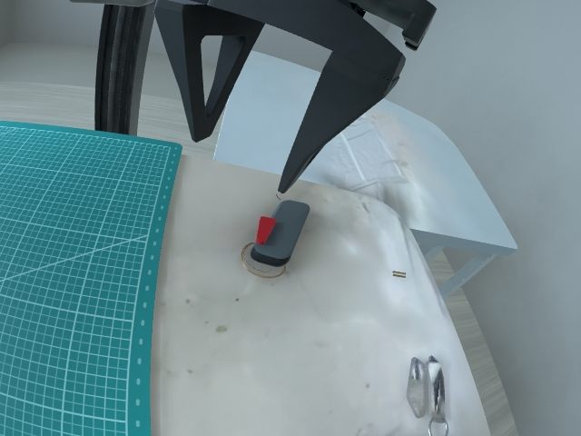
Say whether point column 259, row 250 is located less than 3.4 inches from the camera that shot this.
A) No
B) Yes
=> A)
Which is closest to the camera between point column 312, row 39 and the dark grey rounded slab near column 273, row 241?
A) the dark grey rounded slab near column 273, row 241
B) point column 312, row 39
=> B)
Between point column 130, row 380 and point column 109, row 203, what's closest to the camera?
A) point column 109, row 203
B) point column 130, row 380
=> B)
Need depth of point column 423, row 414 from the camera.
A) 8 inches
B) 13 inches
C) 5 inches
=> C)
